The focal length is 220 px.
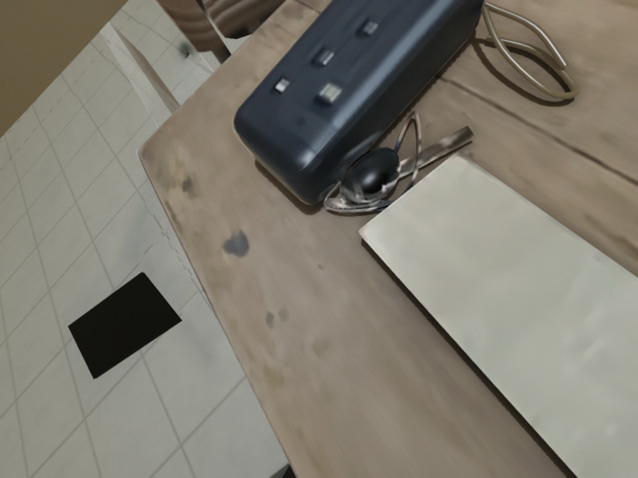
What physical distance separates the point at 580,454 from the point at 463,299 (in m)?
0.06

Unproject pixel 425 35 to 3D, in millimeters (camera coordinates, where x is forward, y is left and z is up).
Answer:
(100, -49, 93)

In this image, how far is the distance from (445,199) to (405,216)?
0.062ft

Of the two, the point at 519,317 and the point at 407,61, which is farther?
the point at 407,61

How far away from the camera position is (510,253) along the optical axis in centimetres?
8.8

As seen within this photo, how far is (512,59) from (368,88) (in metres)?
0.08

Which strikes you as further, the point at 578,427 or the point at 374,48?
the point at 374,48

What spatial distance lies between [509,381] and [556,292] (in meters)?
0.04

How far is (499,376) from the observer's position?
8.0cm

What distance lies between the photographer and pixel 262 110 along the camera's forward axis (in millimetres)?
120

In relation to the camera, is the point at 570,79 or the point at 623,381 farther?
the point at 570,79

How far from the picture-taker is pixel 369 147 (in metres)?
0.13

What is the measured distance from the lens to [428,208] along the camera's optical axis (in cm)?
10.1

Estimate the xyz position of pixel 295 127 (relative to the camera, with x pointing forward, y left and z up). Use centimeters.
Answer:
(10.9, 1.2, 5.6)

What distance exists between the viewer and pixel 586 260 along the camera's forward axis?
8.0 centimetres

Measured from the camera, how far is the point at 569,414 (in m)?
0.07

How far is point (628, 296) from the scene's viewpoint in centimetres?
7.5
